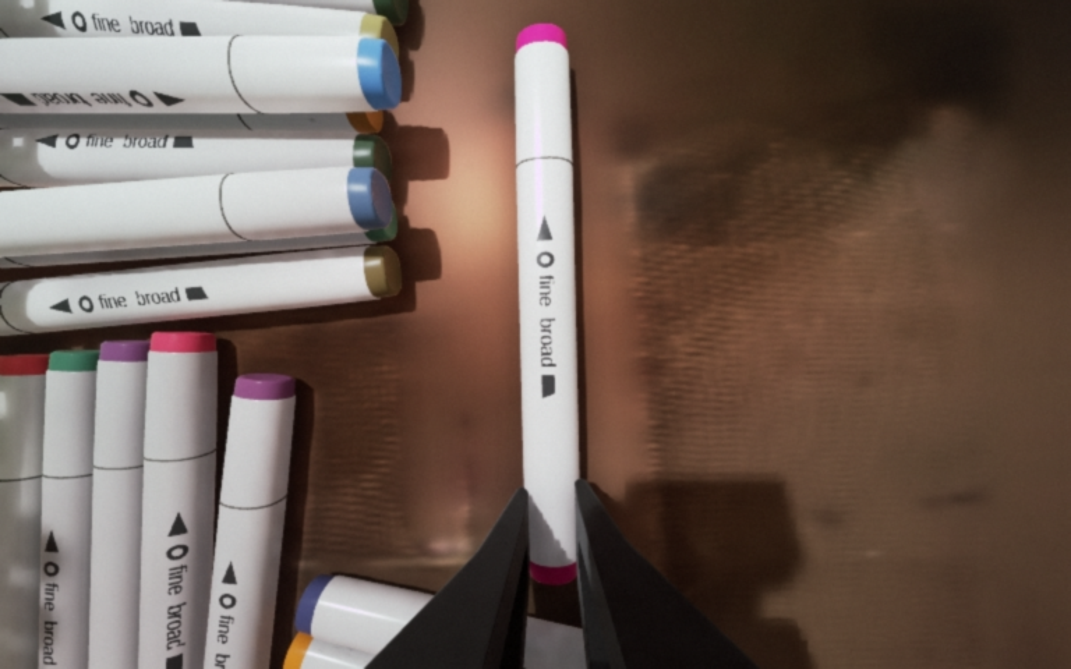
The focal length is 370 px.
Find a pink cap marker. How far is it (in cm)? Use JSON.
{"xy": [543, 300], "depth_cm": 9.8}
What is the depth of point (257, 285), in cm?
10.3
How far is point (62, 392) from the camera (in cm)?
10.7
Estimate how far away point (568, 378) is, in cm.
9.9
